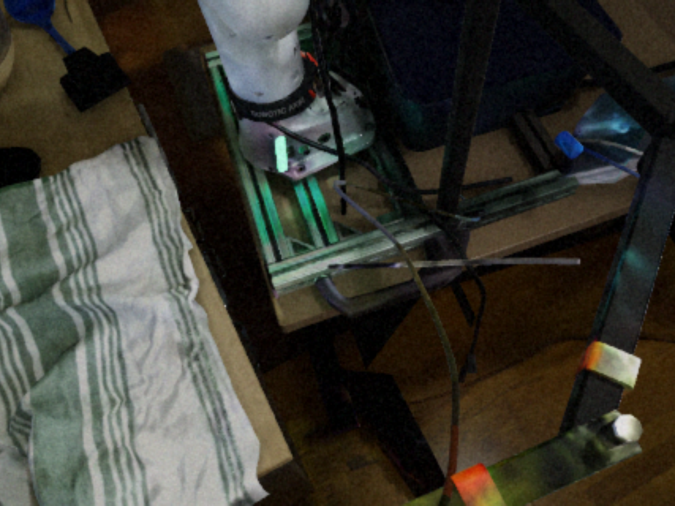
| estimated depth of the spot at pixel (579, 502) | 1.491 m |
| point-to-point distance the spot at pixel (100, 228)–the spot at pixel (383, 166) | 0.442 m |
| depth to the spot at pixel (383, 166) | 0.936 m |
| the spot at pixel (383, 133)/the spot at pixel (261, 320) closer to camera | the spot at pixel (383, 133) |
